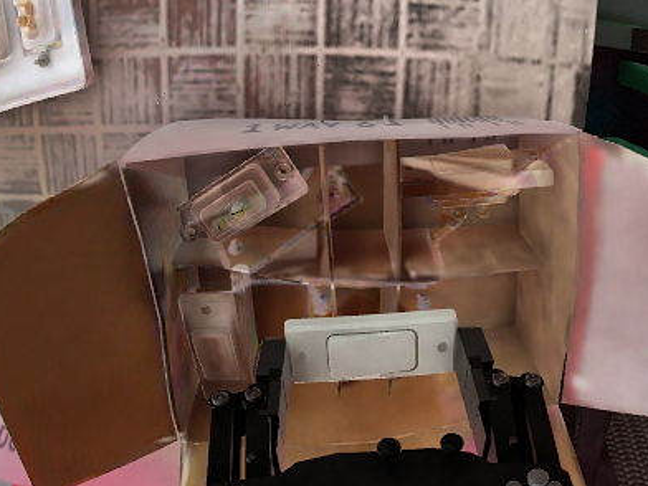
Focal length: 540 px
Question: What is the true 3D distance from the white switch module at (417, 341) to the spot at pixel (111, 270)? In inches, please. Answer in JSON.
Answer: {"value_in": 4}

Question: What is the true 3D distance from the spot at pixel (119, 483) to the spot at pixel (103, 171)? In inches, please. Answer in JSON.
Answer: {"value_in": 7}

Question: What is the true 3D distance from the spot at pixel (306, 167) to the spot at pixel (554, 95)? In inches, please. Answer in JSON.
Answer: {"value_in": 4}

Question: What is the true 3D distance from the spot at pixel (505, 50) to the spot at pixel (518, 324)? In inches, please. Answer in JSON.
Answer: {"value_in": 5}

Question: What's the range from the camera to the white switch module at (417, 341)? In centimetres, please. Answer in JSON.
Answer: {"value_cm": 18}

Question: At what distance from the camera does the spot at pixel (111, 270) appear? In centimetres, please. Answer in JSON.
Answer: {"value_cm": 17}

